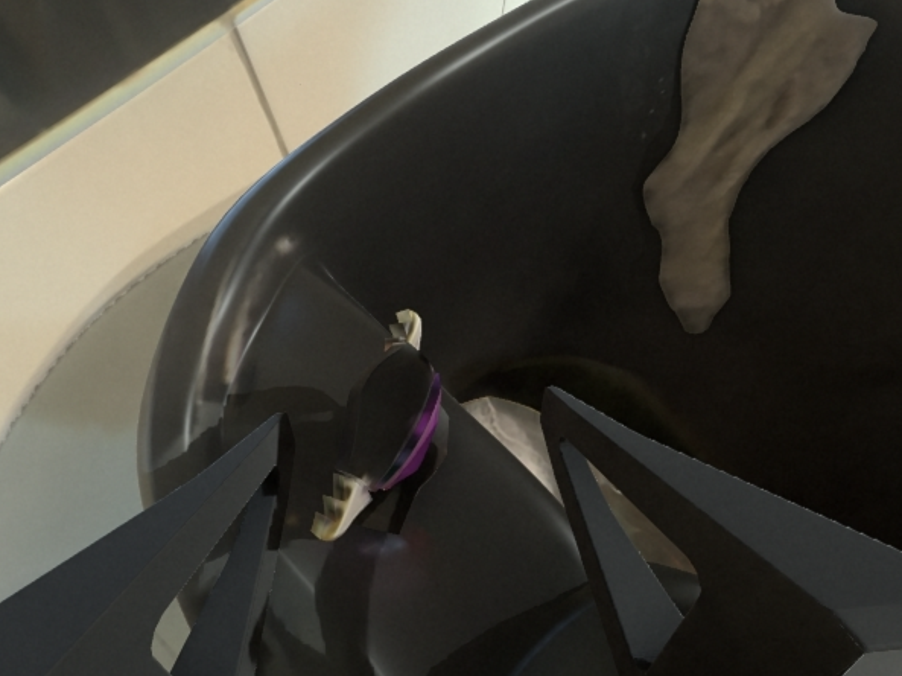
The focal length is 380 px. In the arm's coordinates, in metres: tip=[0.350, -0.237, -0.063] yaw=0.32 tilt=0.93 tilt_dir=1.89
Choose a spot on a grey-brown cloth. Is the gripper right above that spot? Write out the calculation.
Grey-brown cloth: at (781, 19)
Going straight down, the gripper lands at: (418, 425)
Offset right in the image ≈ 0.258 m
Offset up in the image ≈ 0.247 m
Image right, in the arm's axes = (cos(yaw), sin(yaw)) = (cos(0.32), sin(0.32)) = (0.949, 0.315)
Image up, in the arm's axes = (-sin(yaw), cos(yaw)) = (-0.315, 0.949)
Move = offset right × image right + offset up × image up = 0.258 × (0.949, 0.315) + 0.247 × (-0.315, 0.949) = (0.167, 0.316) m
Target = tip + move = (0.350, -0.237) + (0.167, 0.316) = (0.517, 0.079) m
Distance to move = √(0.167² + 0.316²) = 0.357 m
Lined up (within 0.02 m)? 0.357 ≥ 0.02, so no
